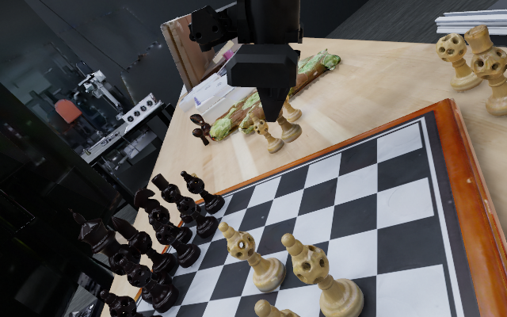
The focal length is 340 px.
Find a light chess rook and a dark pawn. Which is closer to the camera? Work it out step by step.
Light chess rook: at (491, 68), depth ≈ 26.8 cm
Dark pawn: at (169, 298), depth ≈ 33.4 cm
Depths: 26.8 < 33.4
Closer to the camera: light chess rook
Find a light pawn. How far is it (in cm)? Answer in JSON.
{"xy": [291, 132], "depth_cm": 41.0}
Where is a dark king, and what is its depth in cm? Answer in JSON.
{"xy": [101, 242], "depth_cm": 33.4}
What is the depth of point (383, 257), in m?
0.226
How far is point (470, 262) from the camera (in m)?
0.187
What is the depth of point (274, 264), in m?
0.271
